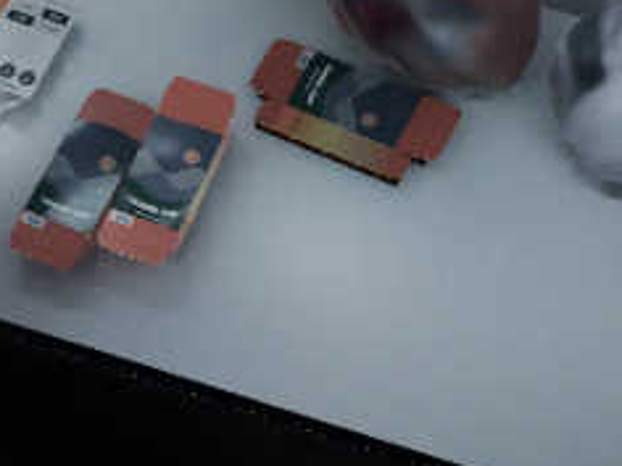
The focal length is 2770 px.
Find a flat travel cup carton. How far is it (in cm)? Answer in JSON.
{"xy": [370, 111], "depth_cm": 447.3}
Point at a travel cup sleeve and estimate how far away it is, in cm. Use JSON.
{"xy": [196, 111], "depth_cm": 445.0}
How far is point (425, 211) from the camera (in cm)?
439.4
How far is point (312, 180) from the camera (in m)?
4.440
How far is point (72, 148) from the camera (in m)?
4.444
